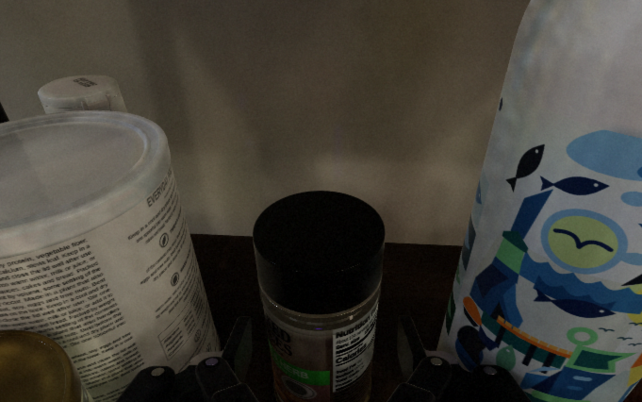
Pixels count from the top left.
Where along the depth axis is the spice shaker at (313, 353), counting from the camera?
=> Its depth is about 169 mm.
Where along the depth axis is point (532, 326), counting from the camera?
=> Its depth is about 132 mm.
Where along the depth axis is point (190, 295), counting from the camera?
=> Its depth is about 198 mm.
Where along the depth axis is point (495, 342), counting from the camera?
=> Its depth is about 147 mm.
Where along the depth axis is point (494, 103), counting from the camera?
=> Its depth is about 363 mm.
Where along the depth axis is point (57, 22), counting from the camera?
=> Its depth is about 367 mm.
